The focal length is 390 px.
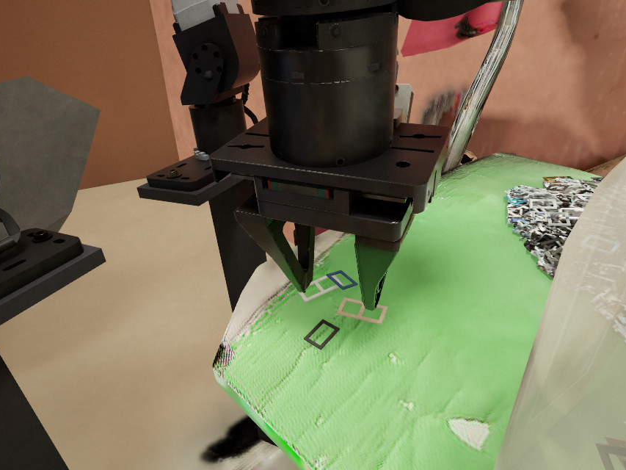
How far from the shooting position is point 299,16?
14.3 centimetres

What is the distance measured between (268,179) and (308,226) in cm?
6.6

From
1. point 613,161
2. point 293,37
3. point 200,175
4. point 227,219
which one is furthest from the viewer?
point 613,161

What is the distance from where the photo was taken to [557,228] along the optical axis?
0.313 metres

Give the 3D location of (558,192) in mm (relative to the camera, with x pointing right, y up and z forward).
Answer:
(226, 39, 370)

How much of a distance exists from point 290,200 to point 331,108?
0.144 ft

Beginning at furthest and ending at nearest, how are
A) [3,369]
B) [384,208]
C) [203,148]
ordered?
1. [203,148]
2. [3,369]
3. [384,208]

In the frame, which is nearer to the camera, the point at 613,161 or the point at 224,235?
the point at 224,235

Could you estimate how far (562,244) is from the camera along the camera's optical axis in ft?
0.952

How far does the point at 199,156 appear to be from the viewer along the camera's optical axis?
0.453 metres

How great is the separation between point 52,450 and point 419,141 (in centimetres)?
35.6

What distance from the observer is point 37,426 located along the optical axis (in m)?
0.293

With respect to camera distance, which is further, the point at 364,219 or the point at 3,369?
the point at 3,369

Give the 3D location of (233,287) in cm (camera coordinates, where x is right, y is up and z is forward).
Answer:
(-11.3, -7.4, 55.4)

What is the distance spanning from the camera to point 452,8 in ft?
0.454

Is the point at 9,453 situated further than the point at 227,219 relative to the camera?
No

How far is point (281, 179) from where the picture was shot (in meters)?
0.175

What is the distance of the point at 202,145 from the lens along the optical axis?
451 mm

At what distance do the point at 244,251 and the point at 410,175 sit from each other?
38.2 centimetres

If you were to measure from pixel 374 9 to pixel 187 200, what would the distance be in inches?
11.59

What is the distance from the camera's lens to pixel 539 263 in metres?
0.283

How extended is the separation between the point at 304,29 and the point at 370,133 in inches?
1.81

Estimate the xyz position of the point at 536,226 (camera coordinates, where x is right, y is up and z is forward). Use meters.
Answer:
(0.177, 0.007, 0.319)
